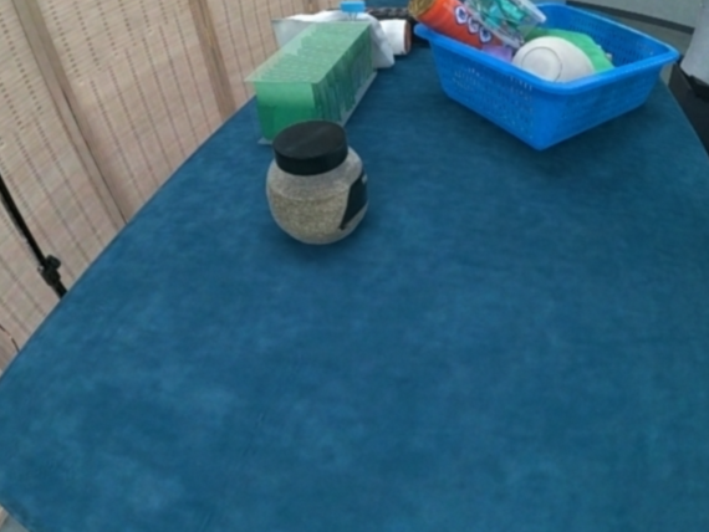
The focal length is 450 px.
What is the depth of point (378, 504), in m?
0.24
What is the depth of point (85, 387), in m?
0.34
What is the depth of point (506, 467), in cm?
24.5
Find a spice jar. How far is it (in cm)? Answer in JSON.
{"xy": [330, 203], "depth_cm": 37.5}
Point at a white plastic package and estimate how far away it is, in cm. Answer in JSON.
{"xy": [297, 25], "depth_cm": 68.5}
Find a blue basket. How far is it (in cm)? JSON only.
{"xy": [579, 110], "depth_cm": 44.3}
